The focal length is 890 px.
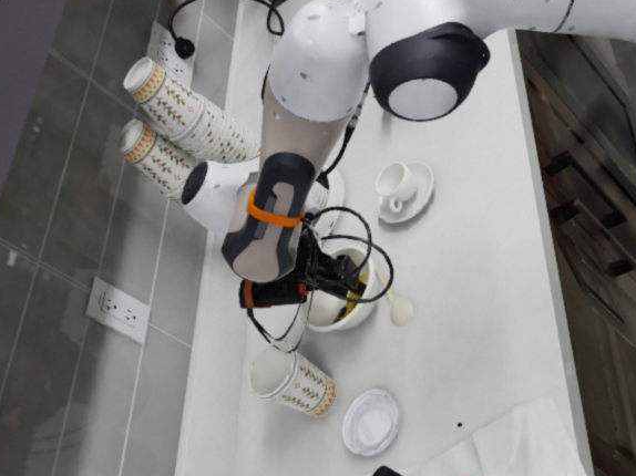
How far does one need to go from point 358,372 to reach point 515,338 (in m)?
0.276

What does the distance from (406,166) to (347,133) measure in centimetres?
38.1

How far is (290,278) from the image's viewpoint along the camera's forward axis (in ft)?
4.143

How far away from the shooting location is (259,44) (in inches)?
81.14

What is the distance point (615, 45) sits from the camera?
8.387 ft

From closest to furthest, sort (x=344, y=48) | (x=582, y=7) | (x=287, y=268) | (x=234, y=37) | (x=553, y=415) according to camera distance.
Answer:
(x=582, y=7) → (x=344, y=48) → (x=553, y=415) → (x=287, y=268) → (x=234, y=37)

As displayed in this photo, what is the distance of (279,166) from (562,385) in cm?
45.1

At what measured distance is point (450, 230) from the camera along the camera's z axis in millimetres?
1387

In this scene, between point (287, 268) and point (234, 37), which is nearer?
point (287, 268)

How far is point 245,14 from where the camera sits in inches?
81.27

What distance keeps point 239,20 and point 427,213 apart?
843 mm

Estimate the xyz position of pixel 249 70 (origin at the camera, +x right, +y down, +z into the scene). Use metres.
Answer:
(-0.152, -0.375, 1.982)

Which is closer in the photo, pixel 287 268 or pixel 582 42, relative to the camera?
pixel 287 268

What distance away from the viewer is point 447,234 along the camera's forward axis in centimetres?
138.8

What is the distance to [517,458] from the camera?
1090mm

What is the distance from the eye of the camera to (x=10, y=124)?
990 mm

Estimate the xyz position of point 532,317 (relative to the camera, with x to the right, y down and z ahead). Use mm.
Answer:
(290, 107, 1197)
